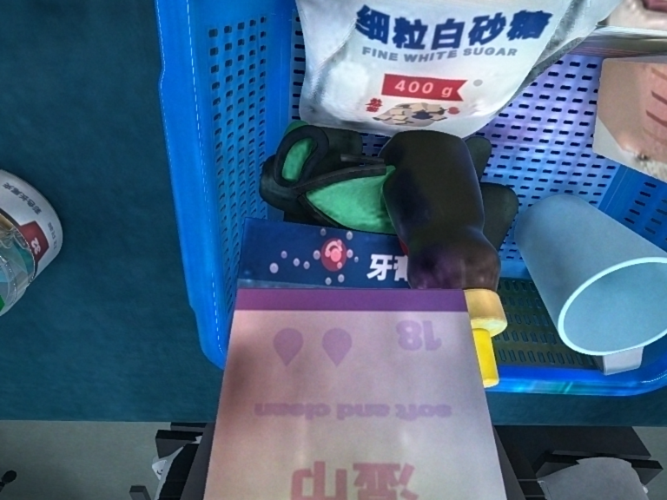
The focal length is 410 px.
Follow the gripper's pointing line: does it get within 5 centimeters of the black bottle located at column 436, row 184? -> Nope
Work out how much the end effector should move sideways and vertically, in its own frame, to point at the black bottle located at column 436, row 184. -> Right: 5.6 centimeters, then up: 3.2 centimeters
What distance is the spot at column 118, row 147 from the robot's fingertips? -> 27.5 centimeters
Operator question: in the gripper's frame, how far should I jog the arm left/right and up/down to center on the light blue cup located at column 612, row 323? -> Right: 19.3 centimeters, then down: 7.1 centimeters
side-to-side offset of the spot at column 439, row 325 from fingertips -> Right: 2.4 centimeters
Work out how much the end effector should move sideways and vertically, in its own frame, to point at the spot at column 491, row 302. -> Right: 7.8 centimeters, then down: 1.5 centimeters
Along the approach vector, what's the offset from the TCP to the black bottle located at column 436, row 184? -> 14.9 centimeters
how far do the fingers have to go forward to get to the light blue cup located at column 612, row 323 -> 15.3 centimeters
